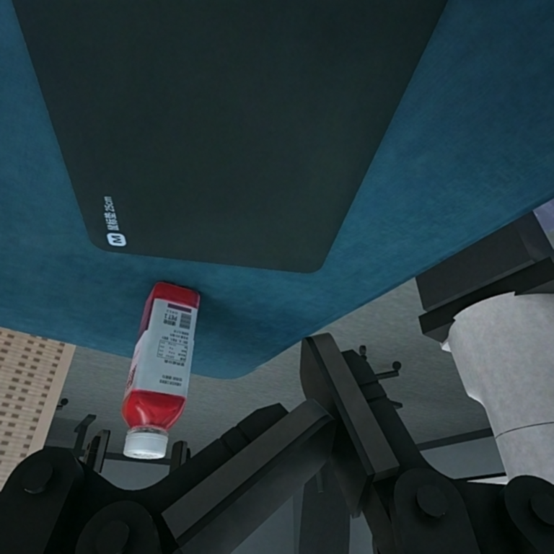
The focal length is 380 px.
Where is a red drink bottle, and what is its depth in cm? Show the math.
Position in the image: (159, 350)
Edges: (147, 432), (180, 287)
Span in pixels = sqrt((180 - 147)^2 + (432 - 287)^2) = 149 px
True span ≈ 16.3 cm
Depth = focal length * true span / span in pixels = 380 * 16.3 / 149 = 41.6 cm
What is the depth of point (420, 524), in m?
0.063
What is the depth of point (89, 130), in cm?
28.7
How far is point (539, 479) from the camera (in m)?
0.069
